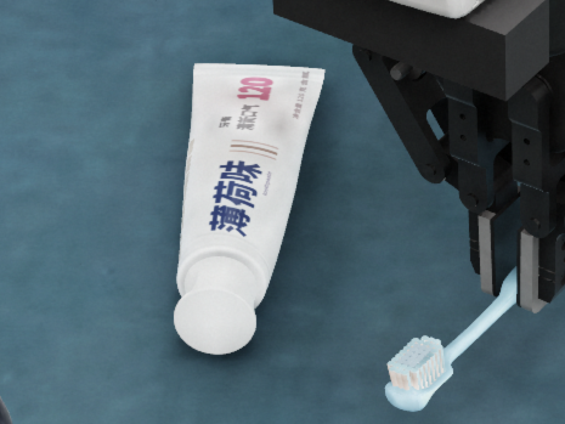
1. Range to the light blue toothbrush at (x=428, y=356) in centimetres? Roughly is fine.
109cm or so.
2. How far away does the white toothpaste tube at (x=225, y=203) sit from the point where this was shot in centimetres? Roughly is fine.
Approximately 122cm.
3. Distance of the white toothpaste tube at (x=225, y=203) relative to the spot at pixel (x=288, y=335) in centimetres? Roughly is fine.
Close to 6cm.
